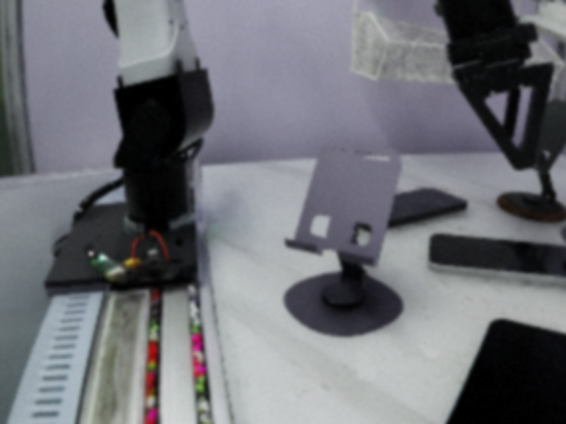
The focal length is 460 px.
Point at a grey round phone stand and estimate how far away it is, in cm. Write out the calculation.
Pixel: (371, 205)
Edge pixels: (343, 141), (343, 336)
Apparent size = 336 − 141 = 195 px
Real size ≈ 13.3 cm
Depth = focal length × real size / apparent size = 460 × 13.3 / 195 = 31.4 cm
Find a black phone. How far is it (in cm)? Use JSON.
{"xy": [509, 393], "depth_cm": 23.1}
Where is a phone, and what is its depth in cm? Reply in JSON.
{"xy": [519, 260], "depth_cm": 38.1}
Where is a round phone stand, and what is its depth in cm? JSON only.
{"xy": [559, 117], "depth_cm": 49.2}
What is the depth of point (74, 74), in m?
0.600
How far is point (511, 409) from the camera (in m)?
0.220
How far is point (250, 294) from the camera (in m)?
0.341
